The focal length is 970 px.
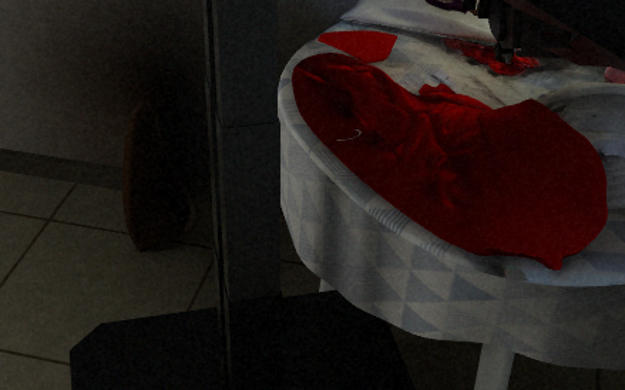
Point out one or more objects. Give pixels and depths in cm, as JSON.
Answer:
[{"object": "white fabric", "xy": [618, 113], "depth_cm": 137.3}, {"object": "large red fabric sheet", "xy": [456, 167], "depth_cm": 137.2}]

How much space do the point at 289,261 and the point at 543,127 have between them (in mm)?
1115

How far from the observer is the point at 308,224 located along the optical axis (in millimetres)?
1535

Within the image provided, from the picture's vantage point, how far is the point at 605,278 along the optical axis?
1242 mm

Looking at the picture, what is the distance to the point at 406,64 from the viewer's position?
1.68 metres

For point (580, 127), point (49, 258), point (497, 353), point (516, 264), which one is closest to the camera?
point (516, 264)

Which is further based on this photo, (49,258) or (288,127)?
(49,258)

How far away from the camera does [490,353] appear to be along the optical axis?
1475mm

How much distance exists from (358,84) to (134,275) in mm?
956

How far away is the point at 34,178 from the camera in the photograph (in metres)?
2.63

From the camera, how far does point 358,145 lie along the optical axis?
146.2 cm

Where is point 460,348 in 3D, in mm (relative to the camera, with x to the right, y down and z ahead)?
(328, 340, 2141)

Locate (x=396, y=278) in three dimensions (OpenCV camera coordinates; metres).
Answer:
(0.118, 0.118, 1.360)

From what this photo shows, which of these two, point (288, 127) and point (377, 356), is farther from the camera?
point (377, 356)

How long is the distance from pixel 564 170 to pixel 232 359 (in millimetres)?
555

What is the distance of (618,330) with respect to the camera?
51.18 inches

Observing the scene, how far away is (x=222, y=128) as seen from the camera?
121.5cm

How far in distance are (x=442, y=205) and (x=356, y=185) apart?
133 millimetres
